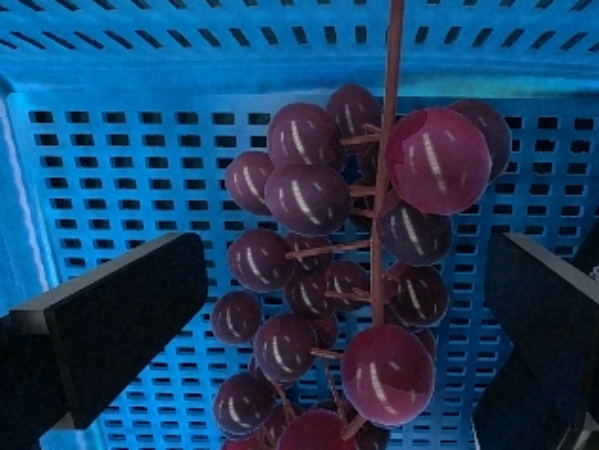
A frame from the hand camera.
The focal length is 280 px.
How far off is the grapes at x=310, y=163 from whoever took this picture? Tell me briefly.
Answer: I'd say 2.4 inches.
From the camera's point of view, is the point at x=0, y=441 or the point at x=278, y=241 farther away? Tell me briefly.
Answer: The point at x=278, y=241 sits farther back.
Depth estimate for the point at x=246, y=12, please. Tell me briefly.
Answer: I'd say 2.5 inches.
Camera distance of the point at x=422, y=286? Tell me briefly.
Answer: The point at x=422, y=286 sits about 2.8 inches away.
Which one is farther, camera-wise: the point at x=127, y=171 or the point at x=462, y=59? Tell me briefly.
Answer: the point at x=127, y=171
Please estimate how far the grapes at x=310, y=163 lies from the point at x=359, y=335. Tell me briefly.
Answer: It comes to 1.6 inches.
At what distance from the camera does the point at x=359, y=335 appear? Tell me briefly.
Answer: Depth: 2.6 inches.
